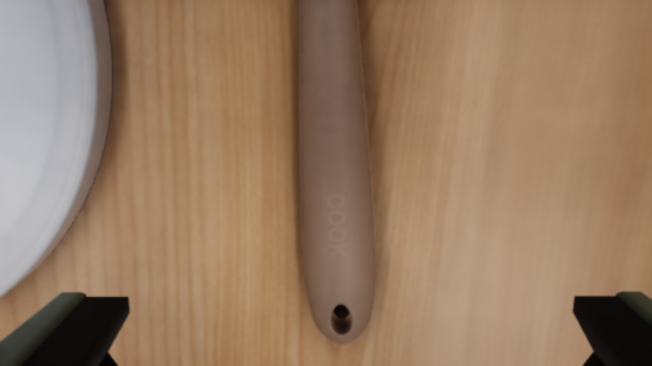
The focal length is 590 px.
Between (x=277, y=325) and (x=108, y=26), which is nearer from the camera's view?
(x=108, y=26)

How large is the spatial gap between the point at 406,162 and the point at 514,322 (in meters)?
0.07

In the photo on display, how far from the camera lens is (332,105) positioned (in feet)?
0.58

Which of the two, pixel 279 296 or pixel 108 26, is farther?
pixel 279 296

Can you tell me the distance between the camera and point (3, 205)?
0.634 feet

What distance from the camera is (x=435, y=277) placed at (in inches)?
8.20

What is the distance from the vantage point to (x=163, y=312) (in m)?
0.21

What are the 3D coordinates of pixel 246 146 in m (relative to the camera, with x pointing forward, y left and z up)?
(0.198, 0.027, 0.012)

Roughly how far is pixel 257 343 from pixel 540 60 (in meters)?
0.14

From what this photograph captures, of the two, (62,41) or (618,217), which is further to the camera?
(618,217)

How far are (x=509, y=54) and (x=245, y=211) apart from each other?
10.2cm

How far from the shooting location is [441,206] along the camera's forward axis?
0.20 m

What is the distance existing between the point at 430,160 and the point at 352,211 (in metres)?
0.03

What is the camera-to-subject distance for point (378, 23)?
0.613 feet

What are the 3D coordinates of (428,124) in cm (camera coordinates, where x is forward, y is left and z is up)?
(19.5, -3.4, 1.9)

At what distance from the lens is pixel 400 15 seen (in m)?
0.19

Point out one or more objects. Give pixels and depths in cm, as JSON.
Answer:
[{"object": "brown slotted skimmer spoon", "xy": [345, 197], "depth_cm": 18.3}]

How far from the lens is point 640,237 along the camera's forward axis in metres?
0.20
